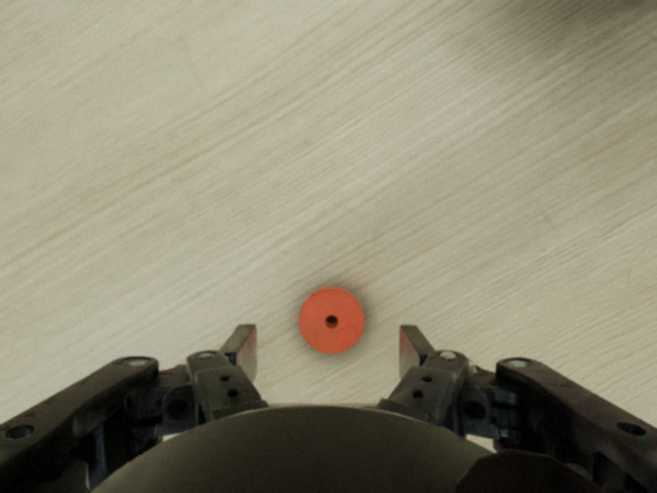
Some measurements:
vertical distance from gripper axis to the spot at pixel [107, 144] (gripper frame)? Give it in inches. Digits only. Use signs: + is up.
3.6

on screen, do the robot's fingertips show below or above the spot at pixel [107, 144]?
below

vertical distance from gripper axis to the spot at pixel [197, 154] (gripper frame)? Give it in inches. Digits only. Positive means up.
3.4

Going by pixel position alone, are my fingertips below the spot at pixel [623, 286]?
yes

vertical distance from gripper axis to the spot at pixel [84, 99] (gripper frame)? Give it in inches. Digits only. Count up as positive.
4.6

